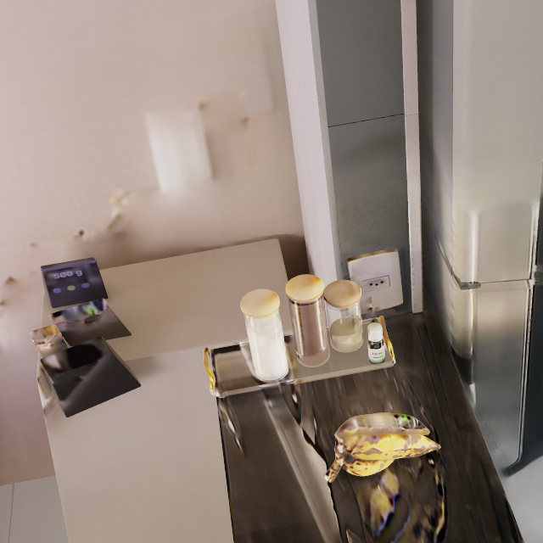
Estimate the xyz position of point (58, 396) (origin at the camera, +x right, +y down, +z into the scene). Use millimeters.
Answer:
(-456, 267, 2046)

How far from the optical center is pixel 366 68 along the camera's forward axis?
1327 mm

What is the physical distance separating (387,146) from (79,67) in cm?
87.0

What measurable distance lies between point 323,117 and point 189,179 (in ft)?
2.86

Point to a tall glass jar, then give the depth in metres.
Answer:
(309,339), 1.526 metres

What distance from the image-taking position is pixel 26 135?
2.11 metres

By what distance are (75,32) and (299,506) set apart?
1112 mm

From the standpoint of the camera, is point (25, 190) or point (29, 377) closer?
point (25, 190)

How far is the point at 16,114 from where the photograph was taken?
207.1 cm

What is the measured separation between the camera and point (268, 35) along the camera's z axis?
2029mm

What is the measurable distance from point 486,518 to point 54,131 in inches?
50.43

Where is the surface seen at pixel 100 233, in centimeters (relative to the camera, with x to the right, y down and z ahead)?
(-41.1, -9.1, 230.4)

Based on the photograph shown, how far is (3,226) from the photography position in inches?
88.68

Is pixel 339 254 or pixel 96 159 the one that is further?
pixel 96 159

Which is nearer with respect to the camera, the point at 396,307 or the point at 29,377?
the point at 396,307

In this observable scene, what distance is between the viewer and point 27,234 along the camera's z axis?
7.471 feet

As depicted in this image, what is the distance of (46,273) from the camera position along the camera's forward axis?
85.92 inches

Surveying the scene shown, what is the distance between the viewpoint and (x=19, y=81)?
202.2cm
